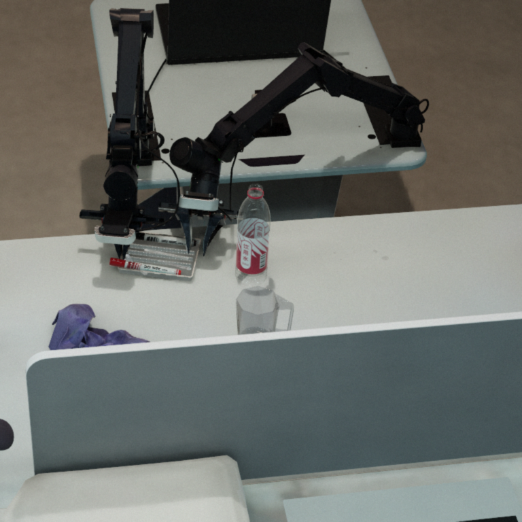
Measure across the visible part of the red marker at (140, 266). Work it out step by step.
Actual span ≈ 14.1 cm
Edge pixels: (110, 261), (180, 273)
Span in the image = √((180 − 110)² + (273 − 261)²) = 71 px
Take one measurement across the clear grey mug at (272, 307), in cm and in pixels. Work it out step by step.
Actual span ≈ 10.6 cm
Edge pixels: (236, 311), (293, 306)
Span in the image = √((293 − 236)² + (311 − 306)²) = 57 px
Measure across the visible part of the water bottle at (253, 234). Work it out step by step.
Actual span ≈ 6.1 cm
Edge pixels: (237, 234), (268, 235)
Span in the image = √((268 − 237)² + (235 − 234)²) = 31 px
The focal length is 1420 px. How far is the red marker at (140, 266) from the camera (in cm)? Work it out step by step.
Distance from the camera = focal length × actual span ÷ span in the image = 1420 × 14.1 ÷ 71 = 282.0 cm
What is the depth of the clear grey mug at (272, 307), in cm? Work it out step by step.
Distance from the camera = focal length × actual span ÷ span in the image = 1420 × 10.6 ÷ 57 = 264.1 cm
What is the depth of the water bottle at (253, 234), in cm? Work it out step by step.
Distance from the camera = focal length × actual span ÷ span in the image = 1420 × 6.1 ÷ 31 = 279.4 cm
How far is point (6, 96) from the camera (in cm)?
459.4
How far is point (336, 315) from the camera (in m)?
2.765
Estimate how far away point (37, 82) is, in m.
4.662
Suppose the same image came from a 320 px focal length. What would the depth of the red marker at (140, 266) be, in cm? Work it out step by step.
Distance from the camera = focal length × actual span ÷ span in the image = 320 × 14.1 ÷ 71 = 63.5 cm
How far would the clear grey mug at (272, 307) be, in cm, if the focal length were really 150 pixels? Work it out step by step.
Distance from the camera = focal length × actual span ÷ span in the image = 150 × 10.6 ÷ 57 = 27.9 cm
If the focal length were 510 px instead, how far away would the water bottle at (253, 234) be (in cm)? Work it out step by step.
Distance from the camera = focal length × actual span ÷ span in the image = 510 × 6.1 ÷ 31 = 100.4 cm
